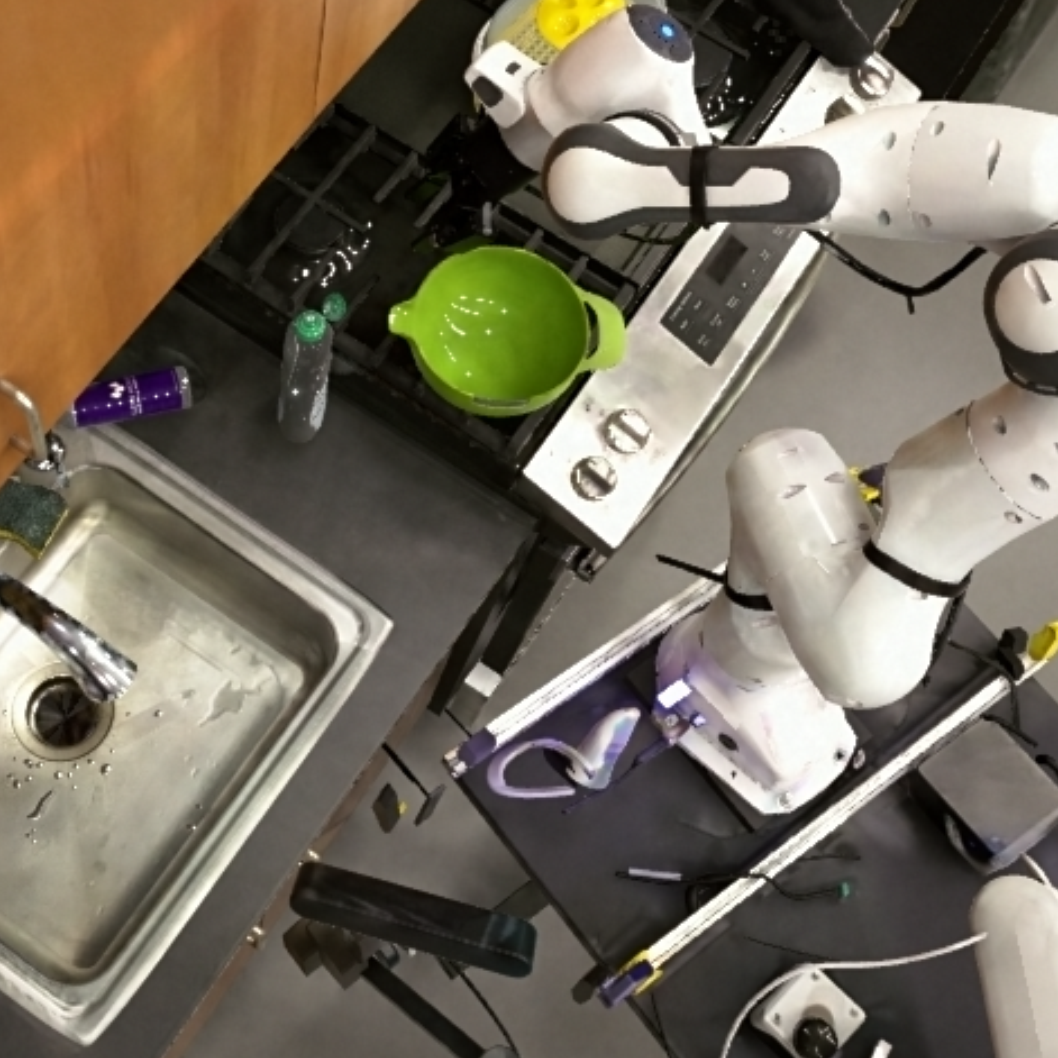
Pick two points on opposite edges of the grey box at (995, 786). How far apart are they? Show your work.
Actual span ≈ 11.6 cm
Opposite edges: (943, 834), (1028, 757)
Apparent span = √((1028 - 943)² + (834 - 757)²) = 115 px
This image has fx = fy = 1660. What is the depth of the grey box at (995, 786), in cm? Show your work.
Distance from the camera = focal length · actual span / apparent span = 1660 · 11.6 / 115 = 167.4 cm
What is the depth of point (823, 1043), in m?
1.56
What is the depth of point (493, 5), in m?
2.09
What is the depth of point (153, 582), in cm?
194.4
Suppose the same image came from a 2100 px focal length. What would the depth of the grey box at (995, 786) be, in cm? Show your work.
Distance from the camera = focal length · actual span / apparent span = 2100 · 11.6 / 115 = 211.8 cm
